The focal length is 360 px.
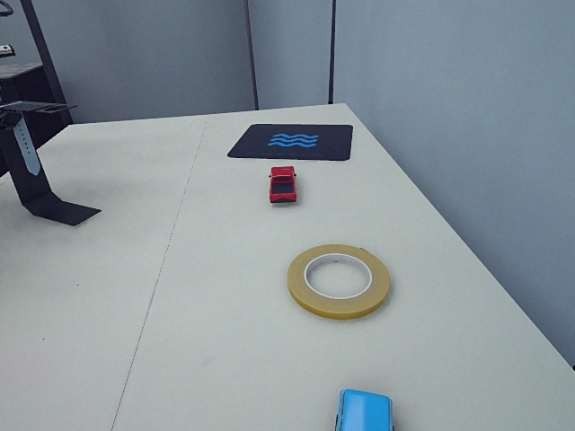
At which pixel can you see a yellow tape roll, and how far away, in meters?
(308,301), 0.385 meters

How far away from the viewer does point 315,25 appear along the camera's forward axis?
1.458 m

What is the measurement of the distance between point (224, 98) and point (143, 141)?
1.466m

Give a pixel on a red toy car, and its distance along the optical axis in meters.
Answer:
(280, 178), 0.596 meters

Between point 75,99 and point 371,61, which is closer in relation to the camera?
point 371,61

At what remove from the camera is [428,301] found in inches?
15.49

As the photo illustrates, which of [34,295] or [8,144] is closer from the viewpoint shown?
[34,295]

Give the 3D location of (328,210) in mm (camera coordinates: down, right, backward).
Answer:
(-8, 63, -558)

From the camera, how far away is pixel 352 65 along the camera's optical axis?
1.246 metres

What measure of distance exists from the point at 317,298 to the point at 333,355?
64 mm

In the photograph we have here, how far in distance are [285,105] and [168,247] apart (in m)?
1.414

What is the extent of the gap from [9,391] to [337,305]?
319mm

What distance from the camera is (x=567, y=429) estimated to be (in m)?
0.280

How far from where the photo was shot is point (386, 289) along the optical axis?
15.57 inches

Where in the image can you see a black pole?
[27,13]

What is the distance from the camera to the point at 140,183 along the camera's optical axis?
2.193 ft

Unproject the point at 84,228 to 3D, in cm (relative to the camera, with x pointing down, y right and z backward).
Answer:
(2.0, -31.4, -54.6)

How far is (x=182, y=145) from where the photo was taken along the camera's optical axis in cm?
82.8

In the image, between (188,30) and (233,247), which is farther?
(188,30)

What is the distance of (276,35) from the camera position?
1.628 metres
